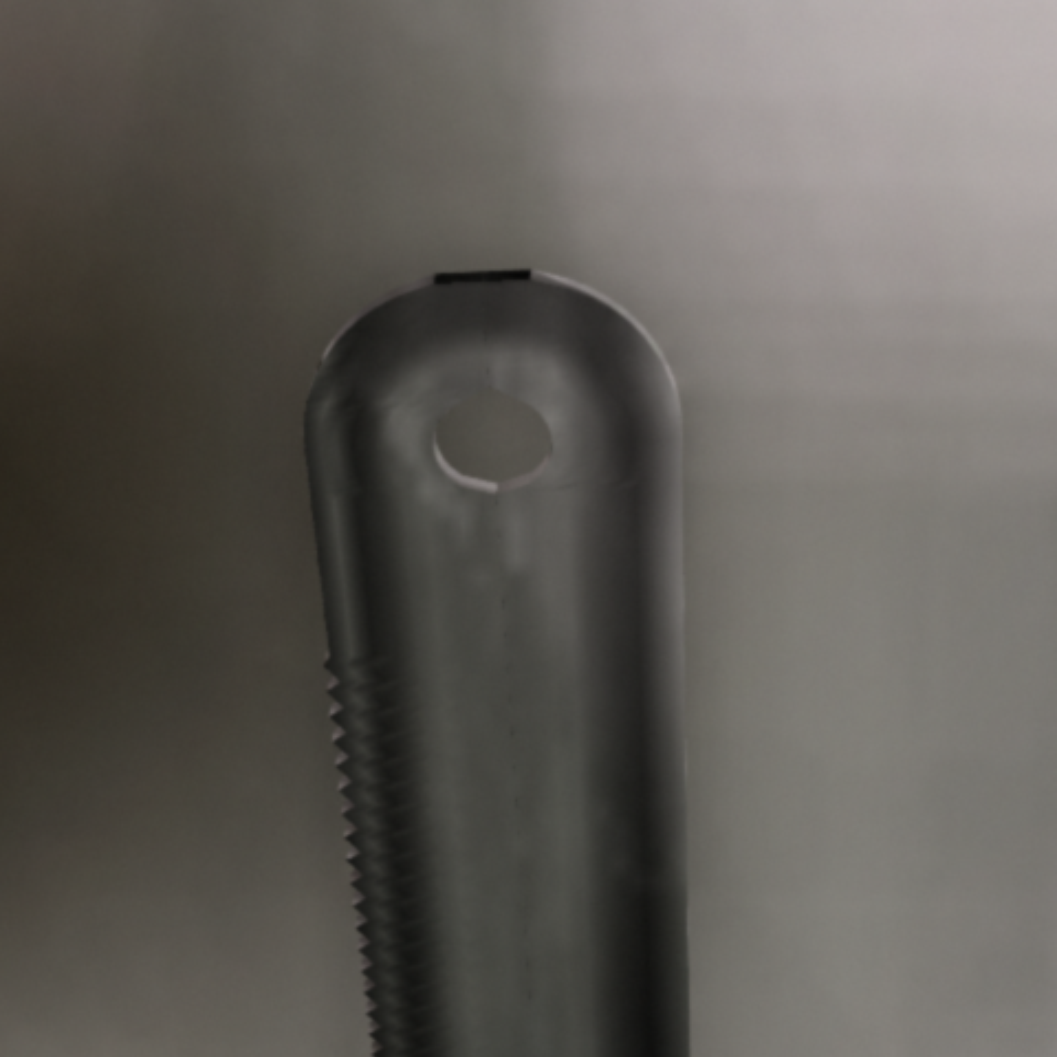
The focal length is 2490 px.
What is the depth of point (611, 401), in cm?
7.4
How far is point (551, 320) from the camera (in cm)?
7.2
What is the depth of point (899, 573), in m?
0.13
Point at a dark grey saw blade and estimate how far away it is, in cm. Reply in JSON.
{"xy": [498, 661], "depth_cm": 8.0}
